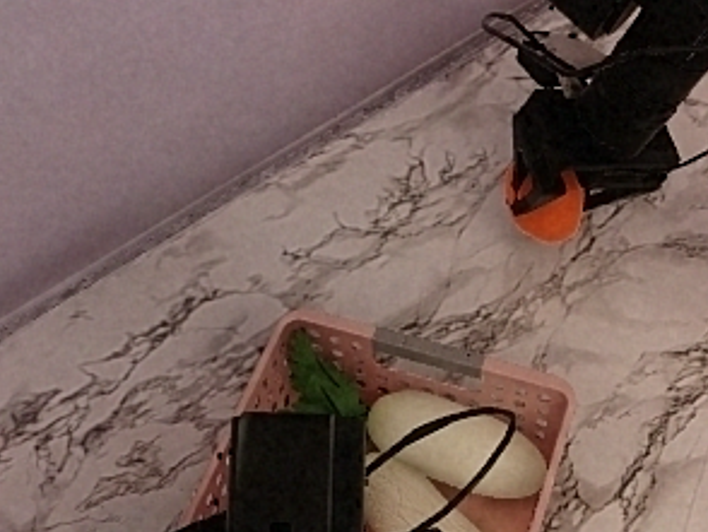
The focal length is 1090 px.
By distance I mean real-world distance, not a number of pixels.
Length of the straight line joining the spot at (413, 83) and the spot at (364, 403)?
about 35.0 centimetres
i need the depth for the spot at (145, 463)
about 78.7 centimetres
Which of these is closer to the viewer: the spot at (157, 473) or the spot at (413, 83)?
the spot at (157, 473)
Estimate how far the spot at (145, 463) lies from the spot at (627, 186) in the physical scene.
about 39.7 centimetres
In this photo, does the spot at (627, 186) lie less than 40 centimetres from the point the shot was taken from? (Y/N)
N
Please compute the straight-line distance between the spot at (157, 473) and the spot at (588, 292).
about 35.5 centimetres
